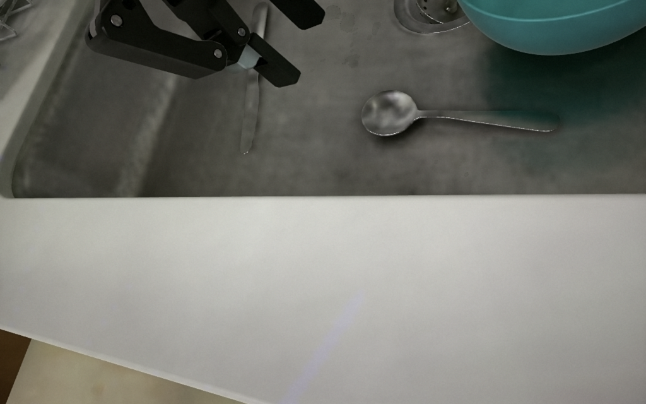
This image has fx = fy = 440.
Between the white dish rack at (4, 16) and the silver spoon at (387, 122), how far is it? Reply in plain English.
The vector from the silver spoon at (387, 122) to the white dish rack at (4, 16) has a length of 525 mm.
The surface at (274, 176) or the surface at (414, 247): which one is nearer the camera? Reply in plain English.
In this photo, of the surface at (274, 176) and the surface at (414, 247), the one closer to the camera is the surface at (414, 247).
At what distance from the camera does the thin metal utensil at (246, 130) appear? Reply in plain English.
The thin metal utensil at (246, 130) has a depth from the camera of 469 mm.
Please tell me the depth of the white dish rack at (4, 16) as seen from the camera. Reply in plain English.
The depth of the white dish rack at (4, 16) is 560 mm.
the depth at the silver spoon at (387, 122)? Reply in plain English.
The estimated depth of the silver spoon at (387, 122) from the camera is 387 mm.
